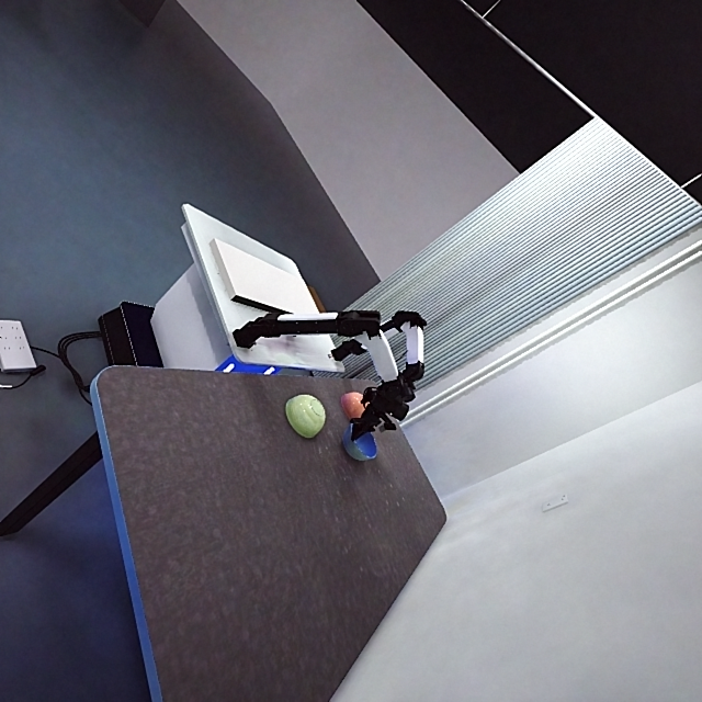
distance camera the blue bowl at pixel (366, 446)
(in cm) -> approx. 128.0 cm
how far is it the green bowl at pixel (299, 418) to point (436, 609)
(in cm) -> approx. 60.4 cm
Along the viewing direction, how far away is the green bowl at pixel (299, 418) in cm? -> approx. 104.7 cm
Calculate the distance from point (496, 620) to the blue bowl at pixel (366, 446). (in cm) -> approx. 69.0 cm
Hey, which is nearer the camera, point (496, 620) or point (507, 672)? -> point (507, 672)
